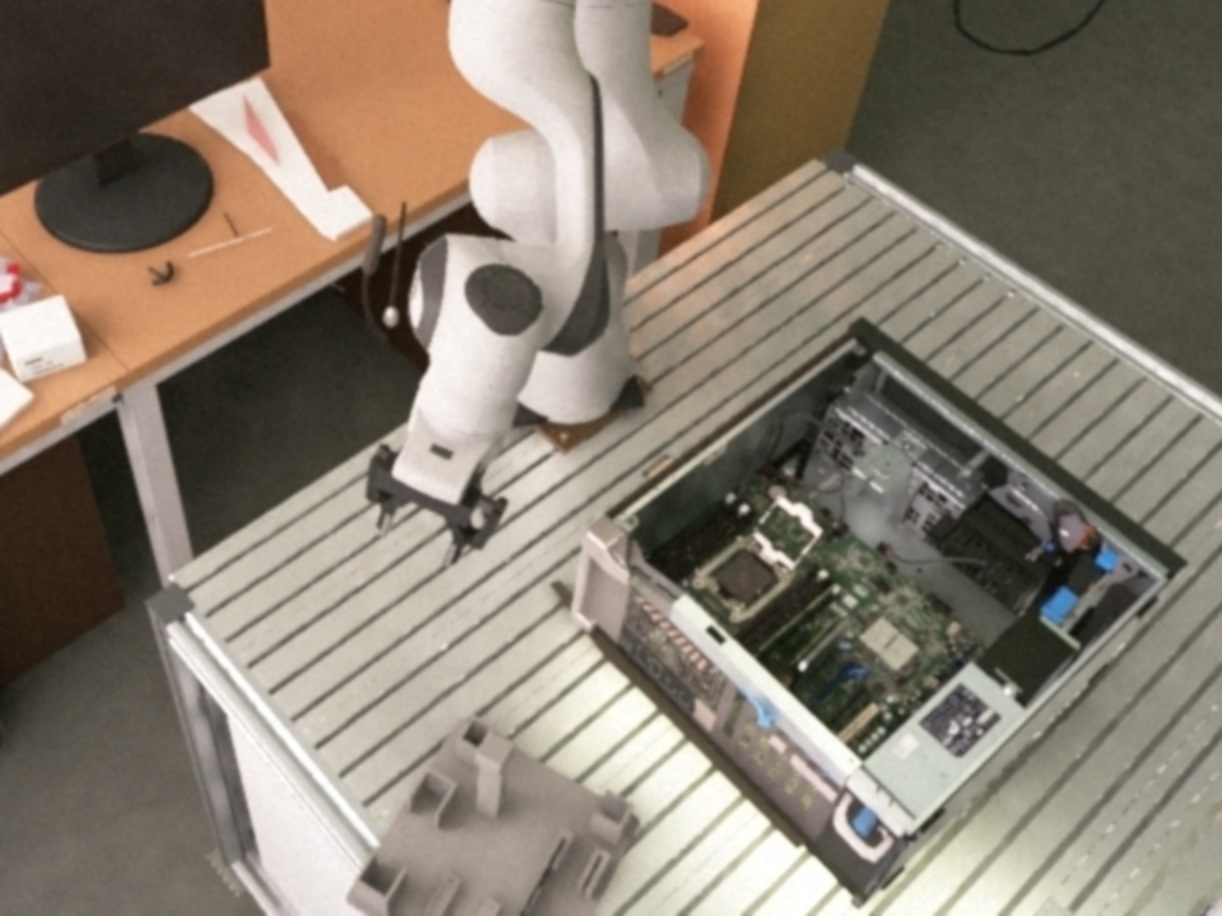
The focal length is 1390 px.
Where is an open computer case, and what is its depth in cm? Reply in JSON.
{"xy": [707, 589], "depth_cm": 154.3}
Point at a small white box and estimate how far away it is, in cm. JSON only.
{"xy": [47, 339], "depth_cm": 183.0}
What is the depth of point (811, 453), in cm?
166.0
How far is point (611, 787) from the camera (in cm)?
140.8
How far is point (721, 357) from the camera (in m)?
1.795
